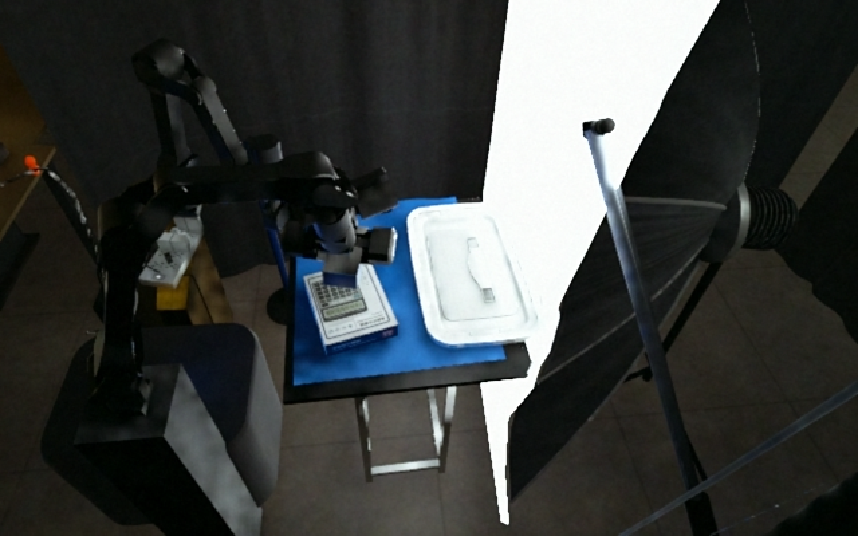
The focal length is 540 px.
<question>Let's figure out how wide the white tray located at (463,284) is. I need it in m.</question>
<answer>0.237 metres</answer>
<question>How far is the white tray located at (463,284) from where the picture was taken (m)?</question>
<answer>1.107 metres</answer>
